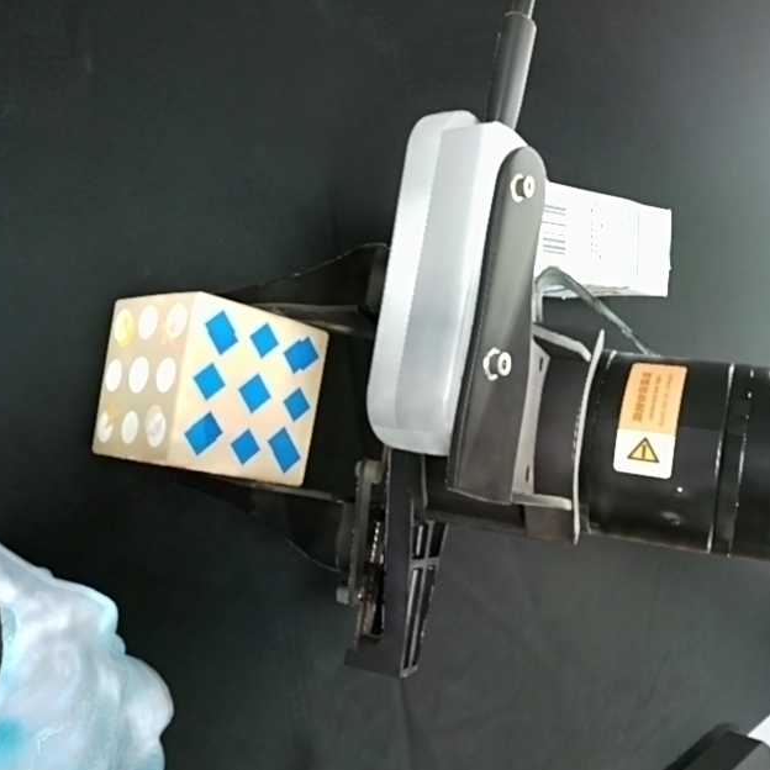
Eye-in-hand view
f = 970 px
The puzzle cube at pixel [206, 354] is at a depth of 0.314 m.
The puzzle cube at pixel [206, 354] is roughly 0.076 m across.
